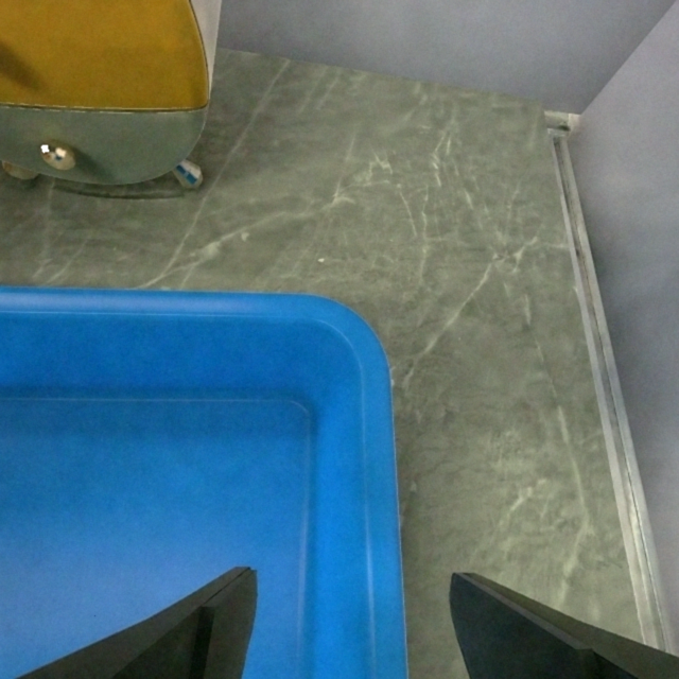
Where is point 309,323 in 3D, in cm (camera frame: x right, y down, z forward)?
(-1.5, -0.8, 16.1)

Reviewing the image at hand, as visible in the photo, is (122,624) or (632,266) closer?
(122,624)

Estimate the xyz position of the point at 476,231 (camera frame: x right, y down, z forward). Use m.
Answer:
(0.145, -0.114, 0.344)

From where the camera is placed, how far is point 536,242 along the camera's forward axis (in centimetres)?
34.8

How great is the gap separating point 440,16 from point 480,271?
28.2cm

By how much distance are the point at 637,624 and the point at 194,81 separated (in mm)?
504

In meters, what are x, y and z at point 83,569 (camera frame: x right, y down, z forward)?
(-0.173, 0.155, 0.220)

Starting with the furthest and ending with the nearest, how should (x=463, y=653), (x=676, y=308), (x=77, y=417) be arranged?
(x=676, y=308), (x=77, y=417), (x=463, y=653)

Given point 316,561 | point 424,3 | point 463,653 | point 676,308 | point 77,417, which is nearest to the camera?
point 463,653

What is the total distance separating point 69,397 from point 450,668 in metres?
0.341

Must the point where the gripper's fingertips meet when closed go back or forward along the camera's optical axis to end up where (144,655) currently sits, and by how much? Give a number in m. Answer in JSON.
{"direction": "back", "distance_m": 0.041}

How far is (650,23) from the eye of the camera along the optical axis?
34.5 cm

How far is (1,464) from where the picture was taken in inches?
9.22

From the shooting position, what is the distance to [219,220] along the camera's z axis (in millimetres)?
317

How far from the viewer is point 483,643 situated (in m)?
0.067

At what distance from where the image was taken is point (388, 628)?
0.405ft

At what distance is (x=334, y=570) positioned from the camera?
6.82 inches

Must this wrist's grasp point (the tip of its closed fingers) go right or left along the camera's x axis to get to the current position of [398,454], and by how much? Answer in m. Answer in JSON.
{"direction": "right", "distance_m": 0.044}

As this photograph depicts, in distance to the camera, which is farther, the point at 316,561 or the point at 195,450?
the point at 195,450

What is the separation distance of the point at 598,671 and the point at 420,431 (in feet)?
0.785

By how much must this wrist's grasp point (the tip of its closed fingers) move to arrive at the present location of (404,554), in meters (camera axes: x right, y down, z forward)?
(0.045, 0.106, 0.163)

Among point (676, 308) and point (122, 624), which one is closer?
point (122, 624)

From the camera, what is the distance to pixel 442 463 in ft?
0.879

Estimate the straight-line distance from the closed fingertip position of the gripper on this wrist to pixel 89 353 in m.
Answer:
0.187

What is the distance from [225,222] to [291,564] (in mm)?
298

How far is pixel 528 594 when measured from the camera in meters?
0.245

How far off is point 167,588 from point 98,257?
0.893ft
